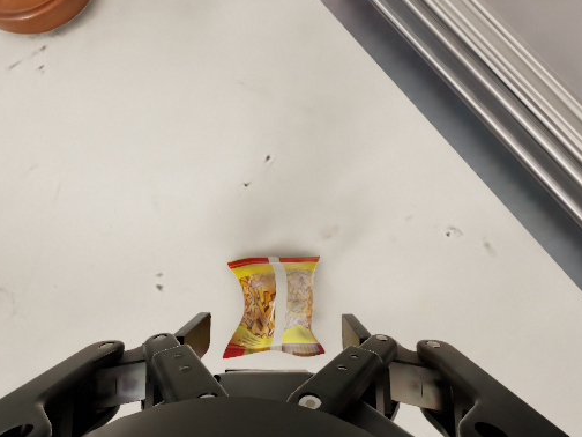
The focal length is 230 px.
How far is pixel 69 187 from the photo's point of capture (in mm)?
228

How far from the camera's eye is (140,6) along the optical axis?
0.813 feet

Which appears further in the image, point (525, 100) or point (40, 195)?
point (525, 100)

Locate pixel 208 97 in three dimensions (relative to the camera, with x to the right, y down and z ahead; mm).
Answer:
(-87, -128, 238)

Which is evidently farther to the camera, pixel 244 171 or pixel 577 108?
pixel 577 108

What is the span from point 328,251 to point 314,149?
10.5 centimetres

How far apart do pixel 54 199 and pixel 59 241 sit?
0.043 metres

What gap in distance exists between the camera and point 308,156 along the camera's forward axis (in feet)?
0.760

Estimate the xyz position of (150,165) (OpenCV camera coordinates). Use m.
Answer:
(-0.144, -0.054, 0.230)

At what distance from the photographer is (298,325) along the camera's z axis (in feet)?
0.576

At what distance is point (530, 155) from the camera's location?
0.317 m

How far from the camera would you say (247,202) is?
227mm

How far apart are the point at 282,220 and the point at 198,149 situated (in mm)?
114

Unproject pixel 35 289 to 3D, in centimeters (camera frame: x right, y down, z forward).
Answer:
(-24.9, 6.9, 21.8)

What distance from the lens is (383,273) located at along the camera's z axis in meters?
0.220

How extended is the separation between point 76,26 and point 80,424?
14.38 inches

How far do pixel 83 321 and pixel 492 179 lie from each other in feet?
2.256

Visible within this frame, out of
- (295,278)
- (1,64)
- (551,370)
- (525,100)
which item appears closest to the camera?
(295,278)

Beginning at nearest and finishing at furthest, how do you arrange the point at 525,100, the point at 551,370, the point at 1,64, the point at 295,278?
1. the point at 295,278
2. the point at 551,370
3. the point at 1,64
4. the point at 525,100

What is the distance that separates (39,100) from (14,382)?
280 mm

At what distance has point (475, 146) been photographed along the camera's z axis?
17.72 inches

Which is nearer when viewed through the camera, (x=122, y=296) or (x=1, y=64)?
(x=122, y=296)

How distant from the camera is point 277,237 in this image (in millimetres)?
224
